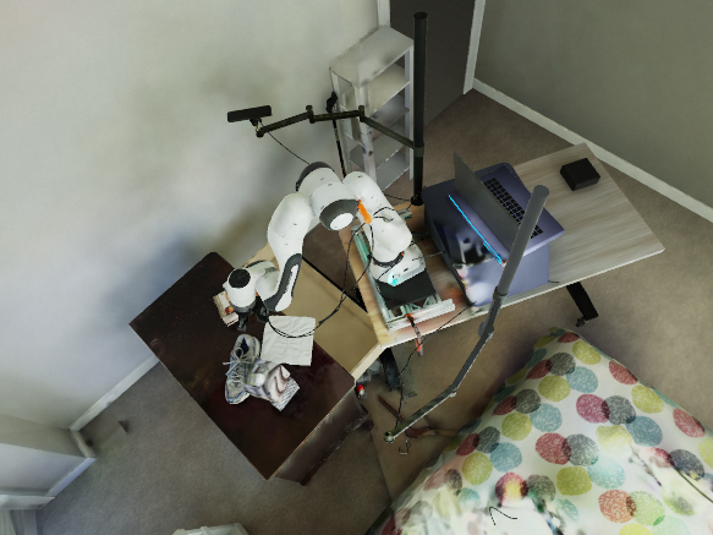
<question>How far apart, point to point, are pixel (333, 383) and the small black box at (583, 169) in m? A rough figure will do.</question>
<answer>Straight line: 1.4 metres.</answer>
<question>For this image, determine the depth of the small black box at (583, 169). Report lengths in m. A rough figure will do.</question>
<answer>I'd say 2.0 metres.</answer>
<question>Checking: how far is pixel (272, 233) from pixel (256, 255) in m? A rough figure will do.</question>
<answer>Around 0.9 metres, point to point.</answer>
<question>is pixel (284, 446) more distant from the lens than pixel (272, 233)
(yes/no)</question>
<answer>yes</answer>
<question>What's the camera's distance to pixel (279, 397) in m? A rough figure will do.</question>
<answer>It's 1.6 metres away.</answer>
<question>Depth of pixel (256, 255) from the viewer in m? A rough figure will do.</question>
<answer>2.3 metres from the camera.</answer>
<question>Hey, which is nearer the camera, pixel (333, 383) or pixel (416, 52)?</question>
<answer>I'd say pixel (416, 52).</answer>
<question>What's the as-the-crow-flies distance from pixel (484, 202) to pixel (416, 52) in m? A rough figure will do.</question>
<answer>I get 0.5 metres.</answer>
